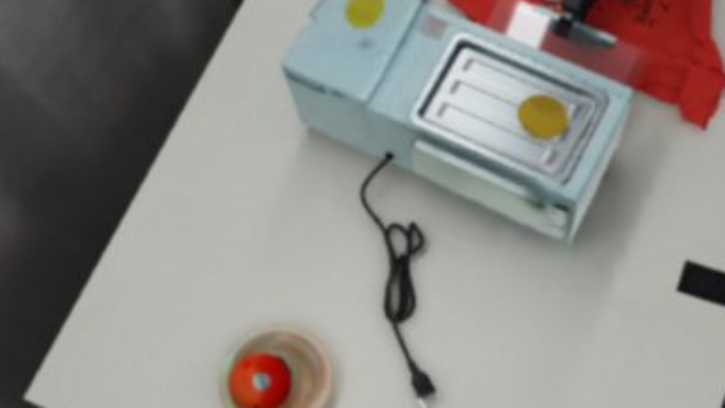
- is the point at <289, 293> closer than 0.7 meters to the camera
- no
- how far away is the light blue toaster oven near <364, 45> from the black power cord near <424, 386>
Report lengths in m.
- The Euclidean distance from the black power cord near <424, 386> to the light blue toaster oven near <364, 45> measures 0.48 meters.
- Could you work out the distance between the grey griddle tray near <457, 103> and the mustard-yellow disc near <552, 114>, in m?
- Between the grey griddle tray near <457, 103> and the mustard-yellow disc near <552, 114>, the distance is 0.13 meters.
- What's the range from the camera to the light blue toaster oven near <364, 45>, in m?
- The distance from the camera to the light blue toaster oven near <364, 45> is 1.43 meters.
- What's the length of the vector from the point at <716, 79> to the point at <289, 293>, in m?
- The distance from the point at <716, 79> to the point at <289, 293> is 0.72 meters.
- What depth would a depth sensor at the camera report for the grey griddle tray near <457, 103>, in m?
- The grey griddle tray near <457, 103> is at a depth of 1.40 meters.
